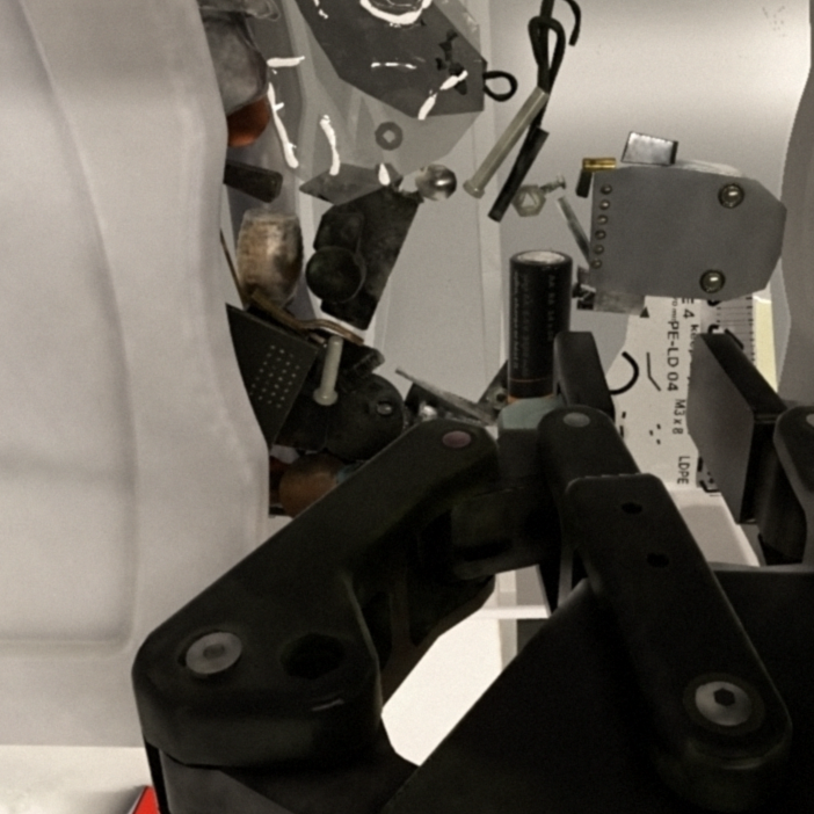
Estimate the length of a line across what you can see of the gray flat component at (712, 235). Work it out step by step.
Physical size ≈ 4.0 cm
Edges: (591, 217), (782, 246)
Apparent size = √((782 - 591)² + (246 - 217)²) = 193 px
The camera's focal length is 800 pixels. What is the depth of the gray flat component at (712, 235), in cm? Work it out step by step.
Distance from the camera = focal length × physical size / apparent size = 800 × 4.0 / 193 = 16.6 cm
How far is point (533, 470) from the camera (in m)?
0.118
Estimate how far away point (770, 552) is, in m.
0.128
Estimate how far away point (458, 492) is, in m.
0.108
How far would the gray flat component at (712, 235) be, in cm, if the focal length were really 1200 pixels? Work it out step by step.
Distance from the camera = focal length × physical size / apparent size = 1200 × 4.0 / 193 = 24.9 cm
